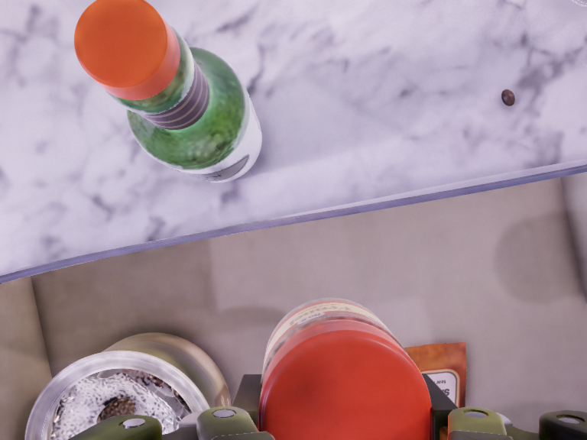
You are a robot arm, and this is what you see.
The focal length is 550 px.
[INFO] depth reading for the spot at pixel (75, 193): 31.3 cm
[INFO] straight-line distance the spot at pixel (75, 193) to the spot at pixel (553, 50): 28.1 cm
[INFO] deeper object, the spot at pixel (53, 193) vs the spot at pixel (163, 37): The spot at pixel (53, 193)
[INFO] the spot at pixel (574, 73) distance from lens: 31.2 cm
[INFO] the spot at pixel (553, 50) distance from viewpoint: 31.2 cm
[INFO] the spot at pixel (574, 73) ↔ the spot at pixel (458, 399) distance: 19.3 cm
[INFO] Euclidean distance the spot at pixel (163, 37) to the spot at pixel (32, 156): 21.3 cm
